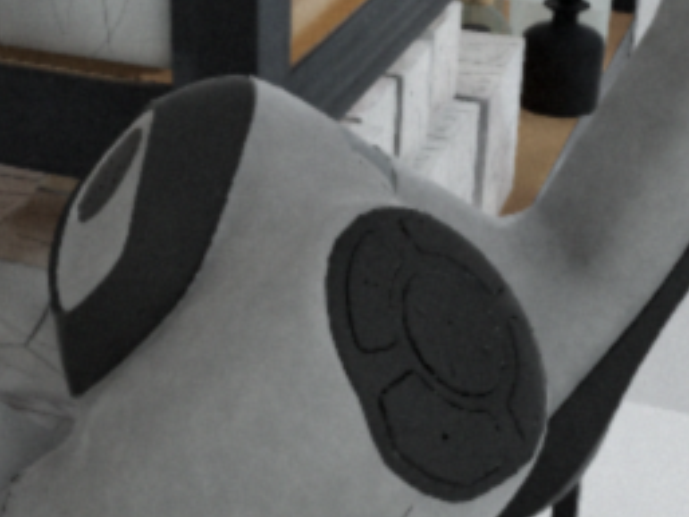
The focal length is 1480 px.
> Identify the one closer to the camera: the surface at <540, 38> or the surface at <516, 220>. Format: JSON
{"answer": "surface at <516, 220>"}
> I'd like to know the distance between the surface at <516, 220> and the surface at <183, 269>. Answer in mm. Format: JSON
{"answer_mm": 144}
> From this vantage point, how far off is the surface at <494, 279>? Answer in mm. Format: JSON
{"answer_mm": 368}
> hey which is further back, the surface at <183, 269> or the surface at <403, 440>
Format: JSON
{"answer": "surface at <183, 269>"}
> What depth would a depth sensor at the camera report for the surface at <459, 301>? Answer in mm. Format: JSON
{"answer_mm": 354}
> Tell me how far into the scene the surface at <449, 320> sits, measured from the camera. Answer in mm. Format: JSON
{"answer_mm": 350}
